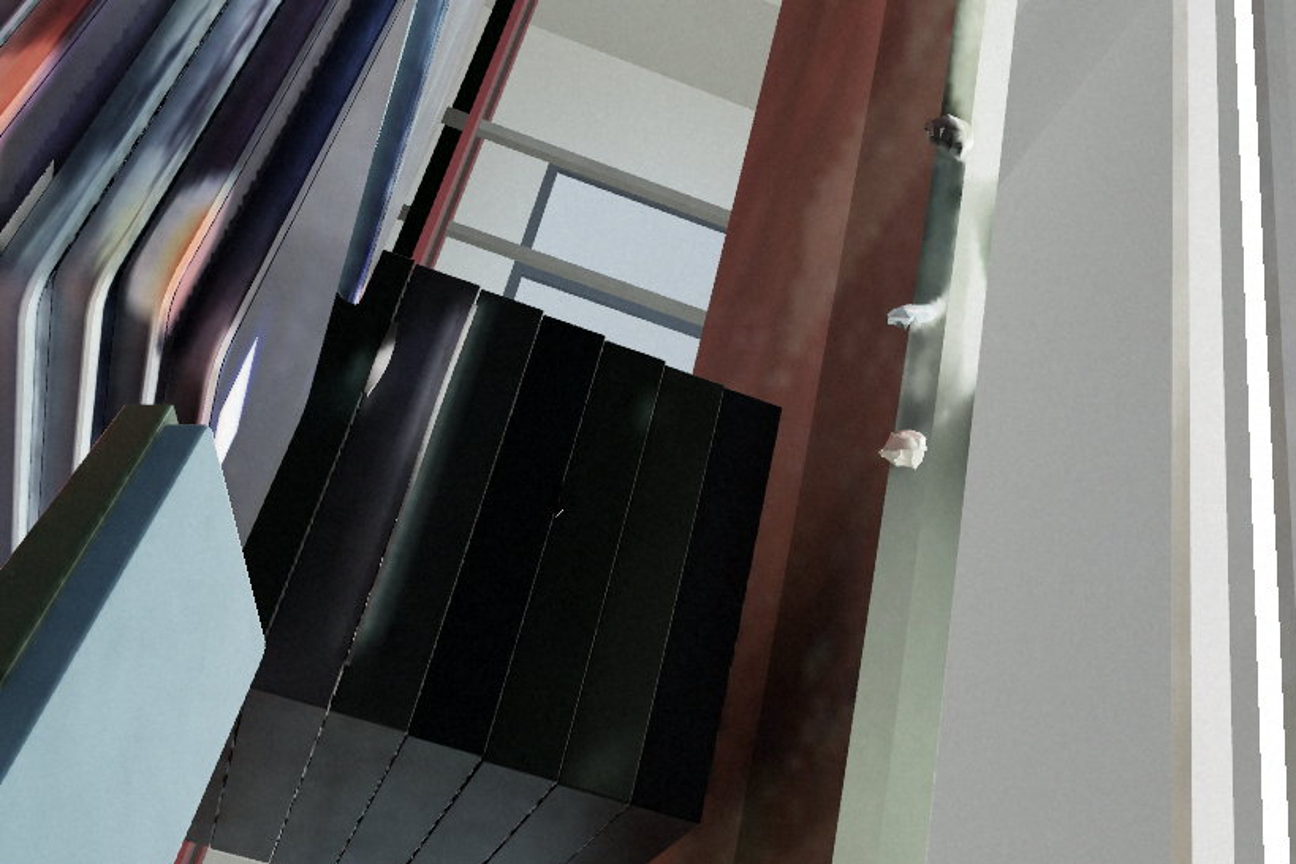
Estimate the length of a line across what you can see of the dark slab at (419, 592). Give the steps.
Real size ≈ 3.0 cm
Endpoints: (381, 578), (449, 603)
Apparent size = √((449 - 381)² + (603 - 578)²) = 72 px
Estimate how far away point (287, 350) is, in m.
0.435
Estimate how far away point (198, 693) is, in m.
0.107
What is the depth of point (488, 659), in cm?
63.2
